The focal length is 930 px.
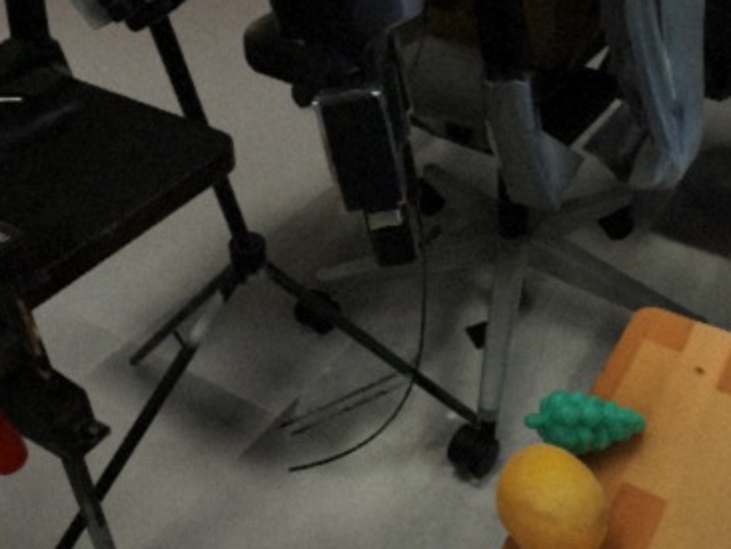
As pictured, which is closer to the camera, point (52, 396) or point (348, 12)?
point (348, 12)

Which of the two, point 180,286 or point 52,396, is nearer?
point 52,396

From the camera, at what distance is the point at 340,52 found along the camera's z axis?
0.43 m

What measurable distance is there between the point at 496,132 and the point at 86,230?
25.23 inches

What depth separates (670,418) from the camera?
0.63 meters

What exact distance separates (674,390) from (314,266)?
1088 millimetres

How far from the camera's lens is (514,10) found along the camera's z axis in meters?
0.98

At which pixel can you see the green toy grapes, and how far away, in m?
(582,422), 0.582 m

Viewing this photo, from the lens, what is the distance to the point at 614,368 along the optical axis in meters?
0.66

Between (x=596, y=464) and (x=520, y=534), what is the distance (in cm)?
9.8

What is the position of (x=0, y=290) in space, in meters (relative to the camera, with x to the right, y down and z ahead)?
(-0.163, 0.006, 0.448)

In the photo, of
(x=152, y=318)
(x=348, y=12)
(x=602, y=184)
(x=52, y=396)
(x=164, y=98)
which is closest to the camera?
(x=348, y=12)

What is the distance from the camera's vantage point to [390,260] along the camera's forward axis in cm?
47.8

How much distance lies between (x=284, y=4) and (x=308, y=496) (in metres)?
0.97

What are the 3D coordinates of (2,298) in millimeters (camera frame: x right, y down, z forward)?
(-170, 10, 470)

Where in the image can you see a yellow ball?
(544, 522)

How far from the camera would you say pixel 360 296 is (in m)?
1.62

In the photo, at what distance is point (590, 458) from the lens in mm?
603

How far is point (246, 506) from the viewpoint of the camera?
129.5 cm
